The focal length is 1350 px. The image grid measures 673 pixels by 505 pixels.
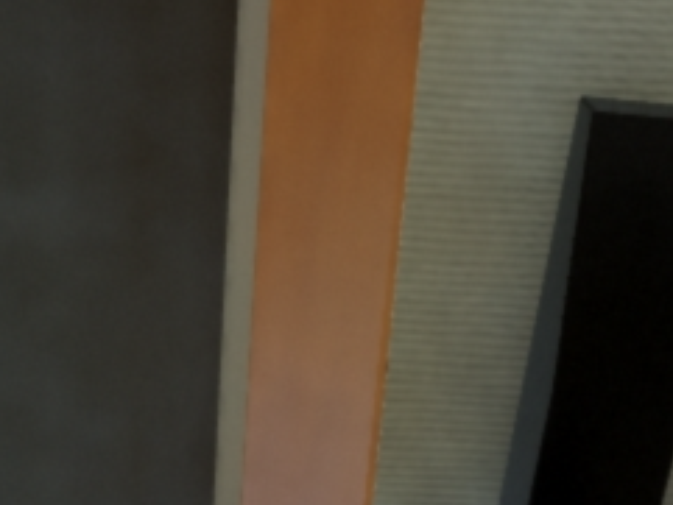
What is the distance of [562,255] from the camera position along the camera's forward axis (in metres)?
0.672

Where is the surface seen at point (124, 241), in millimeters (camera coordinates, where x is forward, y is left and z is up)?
(410, 65, 3)

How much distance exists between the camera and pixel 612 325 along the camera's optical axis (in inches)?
26.11

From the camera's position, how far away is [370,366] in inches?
9.05

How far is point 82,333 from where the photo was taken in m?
0.421

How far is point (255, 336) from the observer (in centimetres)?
23.2

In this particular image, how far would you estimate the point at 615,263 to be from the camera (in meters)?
0.657

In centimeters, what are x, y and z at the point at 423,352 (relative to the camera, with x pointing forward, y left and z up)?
(77.5, -4.9, -5.7)

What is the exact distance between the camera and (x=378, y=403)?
232mm

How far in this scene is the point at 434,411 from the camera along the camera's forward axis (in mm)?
790

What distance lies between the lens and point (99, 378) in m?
0.428

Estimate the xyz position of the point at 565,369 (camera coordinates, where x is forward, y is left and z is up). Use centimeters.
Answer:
(66.6, -11.0, -5.7)
